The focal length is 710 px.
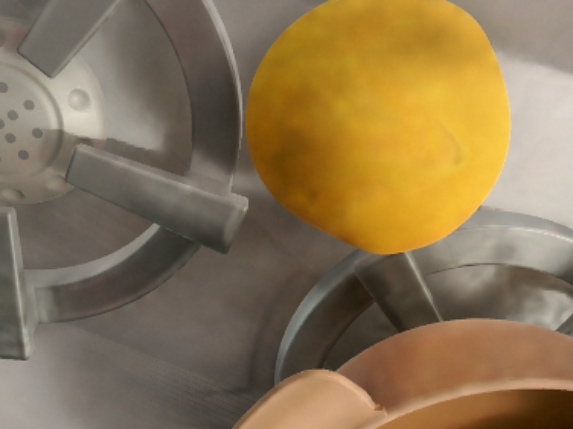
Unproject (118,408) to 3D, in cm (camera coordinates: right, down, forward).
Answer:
(-5.9, 6.8, 24.8)

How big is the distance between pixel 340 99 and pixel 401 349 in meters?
0.064

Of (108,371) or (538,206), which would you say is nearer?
(538,206)

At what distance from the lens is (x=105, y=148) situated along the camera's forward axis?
0.211 metres

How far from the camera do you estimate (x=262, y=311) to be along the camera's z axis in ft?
0.765

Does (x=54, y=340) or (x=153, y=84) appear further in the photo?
(x=54, y=340)

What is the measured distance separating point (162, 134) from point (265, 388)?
0.096 meters

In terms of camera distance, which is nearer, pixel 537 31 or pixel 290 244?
pixel 537 31

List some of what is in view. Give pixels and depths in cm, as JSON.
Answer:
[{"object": "play kitchen", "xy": [34, 84], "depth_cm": 19.3}]

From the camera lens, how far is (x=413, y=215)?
15.4 cm

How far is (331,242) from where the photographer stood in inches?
8.80

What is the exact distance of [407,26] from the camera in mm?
148

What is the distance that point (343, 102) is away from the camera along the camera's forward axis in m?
0.147

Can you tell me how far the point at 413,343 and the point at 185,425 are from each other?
0.113 metres

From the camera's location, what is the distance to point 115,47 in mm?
200

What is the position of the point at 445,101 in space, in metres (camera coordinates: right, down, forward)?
(0.033, -0.023, 0.146)

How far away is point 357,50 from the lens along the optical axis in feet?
0.483

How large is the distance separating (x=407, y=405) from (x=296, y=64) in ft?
0.254
